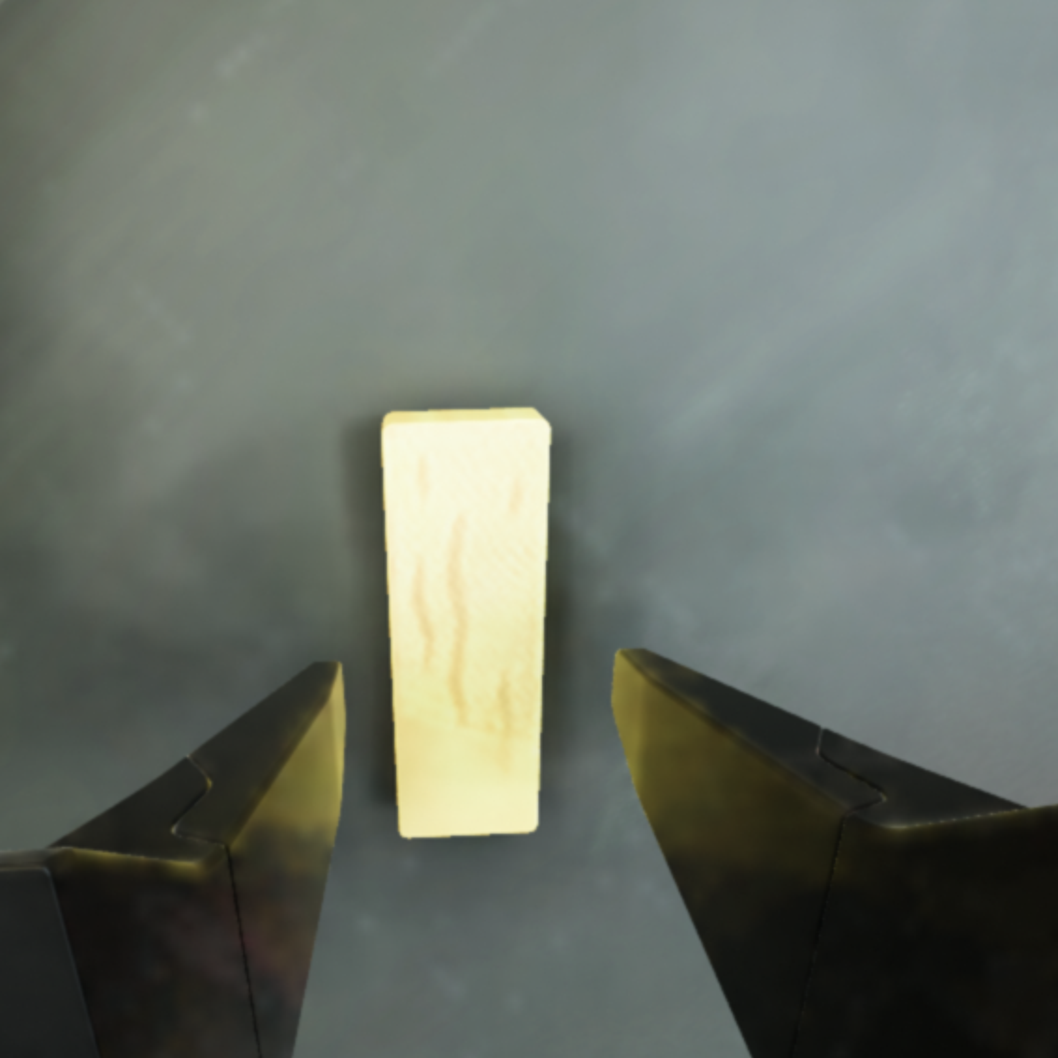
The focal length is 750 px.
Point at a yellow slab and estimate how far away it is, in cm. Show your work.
Position in the image: (462, 786)
Edges: (390, 624), (543, 620)
Size in the image = √((543 − 390)² + (624 − 620)²) = 153 px
Physical size ≈ 2.5 cm
Depth = focal length × physical size ÷ size in the image = 750 × 2.5 ÷ 153 = 12.3 cm
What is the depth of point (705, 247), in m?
0.113
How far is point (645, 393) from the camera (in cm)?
12.1
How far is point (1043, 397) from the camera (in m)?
0.124
